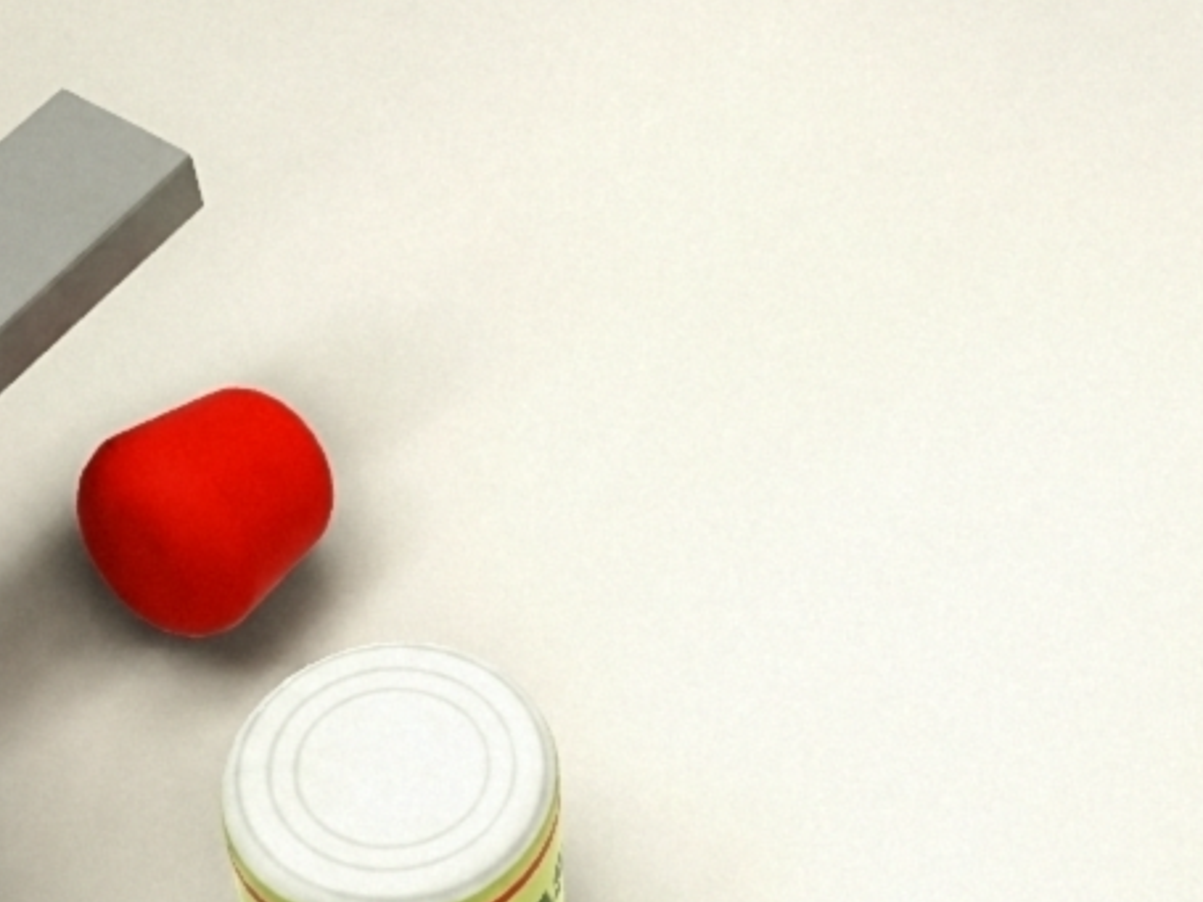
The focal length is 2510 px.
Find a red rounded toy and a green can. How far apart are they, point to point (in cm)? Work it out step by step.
Red rounded toy: pixel (175, 503), depth ≈ 38.3 cm
Green can: pixel (440, 773), depth ≈ 33.7 cm
Gap in the image plane ≈ 6.2 cm
Depth gap = 38.3 − 33.7 = 4.6 cm
Distance = √(gap in the image plane² + depth gap²) = √(6.2² + 4.6²) = 7.7 cm
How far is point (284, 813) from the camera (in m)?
0.331
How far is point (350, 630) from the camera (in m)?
0.413
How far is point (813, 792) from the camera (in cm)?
40.3
